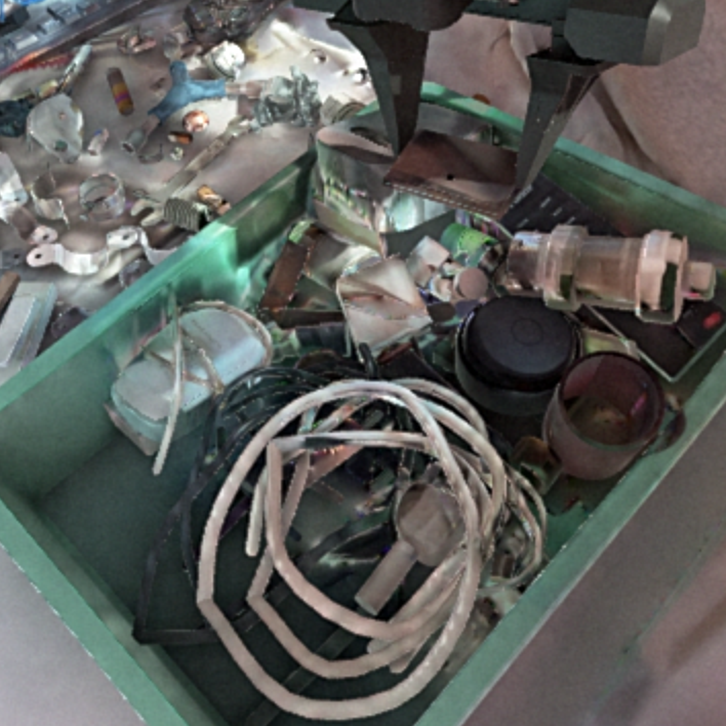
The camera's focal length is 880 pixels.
For the spot at (42, 257) and the brown rectangular plate at (425, 163), whose distance to the camera is larger? Return JSON.
Answer:
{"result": "spot at (42, 257)"}
Could you estimate how far the charger at (210, 347) is from the camera (cm)? Return JSON.
Answer:
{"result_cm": 49}
How much is the distance from the spot at (429, 386) to the charger at (210, 347) (cm)? Return JSON.
Answer:
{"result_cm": 13}
